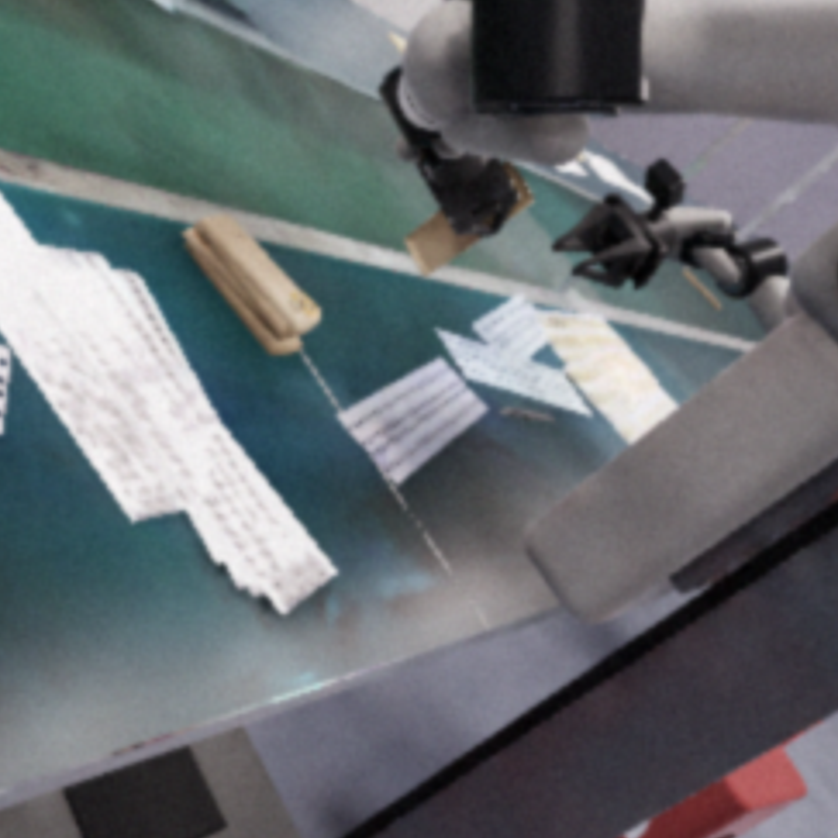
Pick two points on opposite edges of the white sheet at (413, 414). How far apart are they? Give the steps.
Real span ≈ 7.6 cm
Edge pixels: (391, 386), (440, 447)
Span in the image = √((440 − 391)² + (447 − 386)²) = 78 px
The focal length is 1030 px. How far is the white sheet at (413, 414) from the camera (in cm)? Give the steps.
Distance = focal length × real span / span in the image = 1030 × 7.6 / 78 = 100.4 cm
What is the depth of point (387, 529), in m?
0.823
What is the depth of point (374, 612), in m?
0.732
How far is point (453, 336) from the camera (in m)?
1.226
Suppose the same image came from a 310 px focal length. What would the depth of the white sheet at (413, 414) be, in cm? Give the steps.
Distance = focal length × real span / span in the image = 310 × 7.6 / 78 = 30.2 cm
